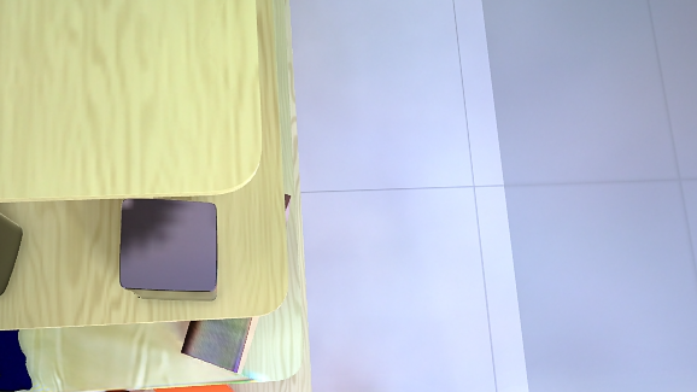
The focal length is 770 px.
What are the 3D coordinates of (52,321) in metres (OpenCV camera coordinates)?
(-0.427, 0.180, 1.096)

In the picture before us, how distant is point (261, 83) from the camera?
4.017 ft

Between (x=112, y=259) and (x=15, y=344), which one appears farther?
(x=15, y=344)

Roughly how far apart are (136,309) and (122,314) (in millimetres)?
21

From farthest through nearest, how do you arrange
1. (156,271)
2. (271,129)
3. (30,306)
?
1. (271,129)
2. (30,306)
3. (156,271)

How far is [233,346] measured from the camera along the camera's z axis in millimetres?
1250

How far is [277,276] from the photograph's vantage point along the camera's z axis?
1.16 m

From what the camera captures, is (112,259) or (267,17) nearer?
(112,259)

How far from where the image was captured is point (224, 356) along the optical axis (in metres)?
1.24

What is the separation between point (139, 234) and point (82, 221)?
0.20 m

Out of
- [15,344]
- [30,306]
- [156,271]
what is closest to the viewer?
[156,271]

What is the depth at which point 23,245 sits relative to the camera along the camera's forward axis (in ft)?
3.65

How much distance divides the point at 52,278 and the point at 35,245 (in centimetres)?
5.5

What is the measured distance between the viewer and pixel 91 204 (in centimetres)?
114.1

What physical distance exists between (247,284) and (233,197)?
0.14 metres

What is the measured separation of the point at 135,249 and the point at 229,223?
0.703 feet

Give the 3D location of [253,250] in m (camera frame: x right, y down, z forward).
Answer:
(-0.144, 0.082, 1.163)

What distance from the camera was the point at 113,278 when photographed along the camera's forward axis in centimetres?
112.3

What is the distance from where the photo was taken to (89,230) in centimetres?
113.2

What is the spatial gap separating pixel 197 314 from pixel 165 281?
0.567ft

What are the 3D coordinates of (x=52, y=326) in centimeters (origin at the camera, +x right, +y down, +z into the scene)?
(-42.6, 18.7, 109.4)

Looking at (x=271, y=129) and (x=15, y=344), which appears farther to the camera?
(x=15, y=344)

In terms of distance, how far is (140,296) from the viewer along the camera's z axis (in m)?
1.08
